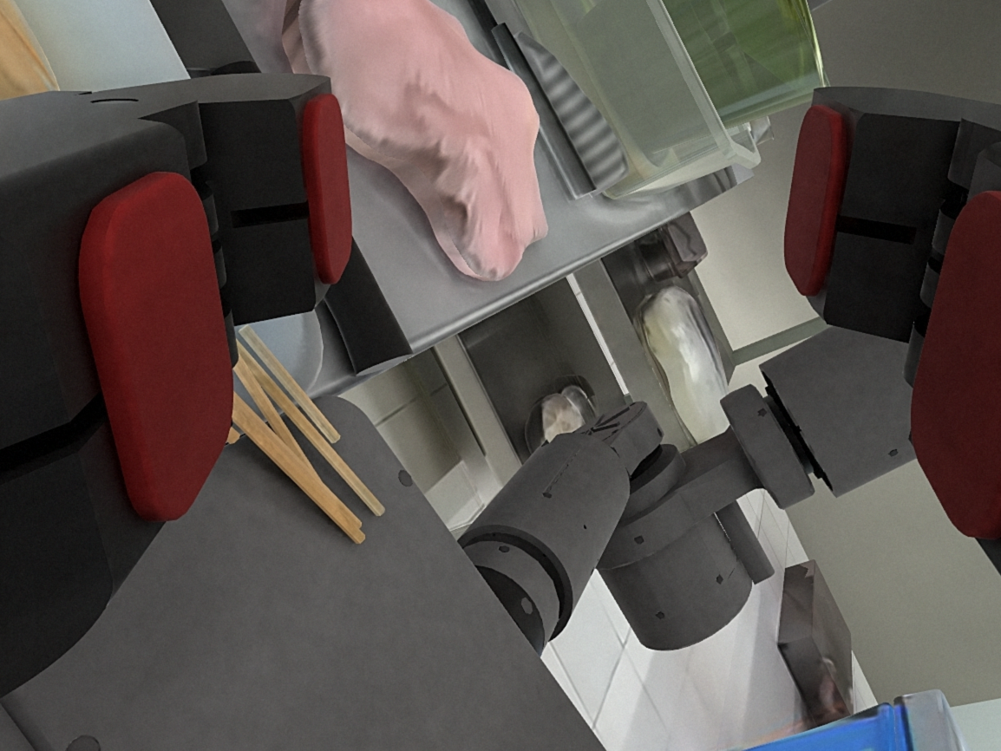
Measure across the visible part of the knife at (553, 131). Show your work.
Actual size: about 13.0 cm
Endpoints: (498, 25), (586, 194)
Apparent size = sqrt((586 - 498)^2 + (194 - 25)^2) = 191 px
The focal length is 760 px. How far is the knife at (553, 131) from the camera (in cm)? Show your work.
Depth = focal length * actual size / apparent size = 760 * 13.0 / 191 = 51.7 cm
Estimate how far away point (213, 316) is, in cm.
9.1
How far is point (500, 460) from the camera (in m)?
1.50
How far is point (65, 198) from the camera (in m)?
0.06
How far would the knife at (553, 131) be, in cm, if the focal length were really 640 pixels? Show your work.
Depth = focal length * actual size / apparent size = 640 * 13.0 / 191 = 43.6 cm
